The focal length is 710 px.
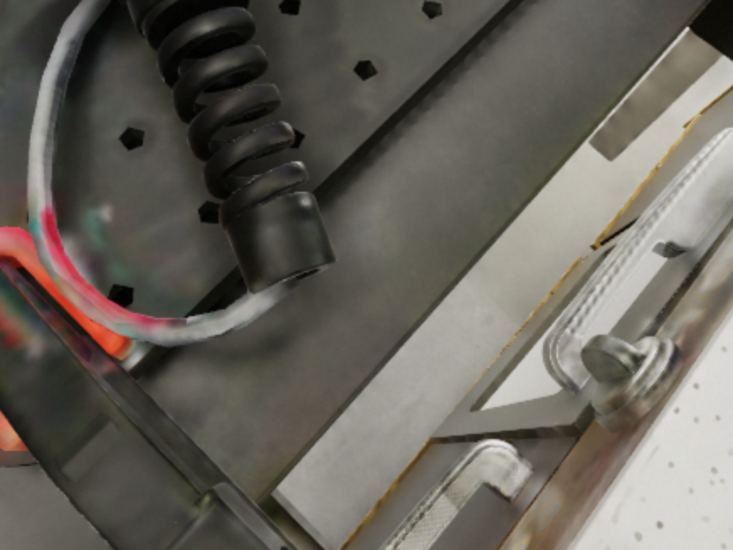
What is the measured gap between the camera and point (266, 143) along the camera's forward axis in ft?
0.429

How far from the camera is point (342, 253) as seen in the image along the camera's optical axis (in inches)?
6.65

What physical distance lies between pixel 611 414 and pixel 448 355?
20.53 inches

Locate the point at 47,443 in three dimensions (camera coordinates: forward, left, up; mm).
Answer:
(113, 49, -24)

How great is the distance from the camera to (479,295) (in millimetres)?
902

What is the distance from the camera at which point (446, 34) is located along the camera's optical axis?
0.560 ft

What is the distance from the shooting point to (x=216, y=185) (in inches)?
5.30

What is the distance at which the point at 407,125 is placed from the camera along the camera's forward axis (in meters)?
0.178

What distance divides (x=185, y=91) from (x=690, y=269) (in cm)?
39.3

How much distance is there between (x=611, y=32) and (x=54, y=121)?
5.75 inches

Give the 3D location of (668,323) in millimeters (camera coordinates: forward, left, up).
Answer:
(416, -175, -24)

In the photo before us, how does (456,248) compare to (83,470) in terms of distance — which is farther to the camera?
(456,248)

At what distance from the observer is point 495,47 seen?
0.609ft

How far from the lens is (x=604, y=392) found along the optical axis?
0.371 metres

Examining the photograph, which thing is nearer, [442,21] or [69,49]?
[69,49]

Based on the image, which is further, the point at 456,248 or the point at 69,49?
the point at 456,248

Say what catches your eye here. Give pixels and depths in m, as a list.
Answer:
- oven knob (614, 359): 0.357 m

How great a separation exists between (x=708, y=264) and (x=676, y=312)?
0.041 metres
